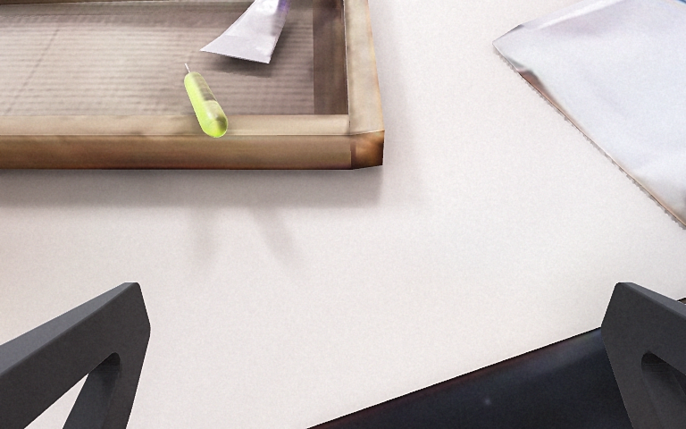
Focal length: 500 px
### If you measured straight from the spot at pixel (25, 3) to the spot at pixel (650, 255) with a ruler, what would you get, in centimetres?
Straight line: 35 cm.

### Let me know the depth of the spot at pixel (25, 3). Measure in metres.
Its depth is about 0.30 m.

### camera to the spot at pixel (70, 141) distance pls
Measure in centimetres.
Around 21 cm.

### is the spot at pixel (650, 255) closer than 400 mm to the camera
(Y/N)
Y

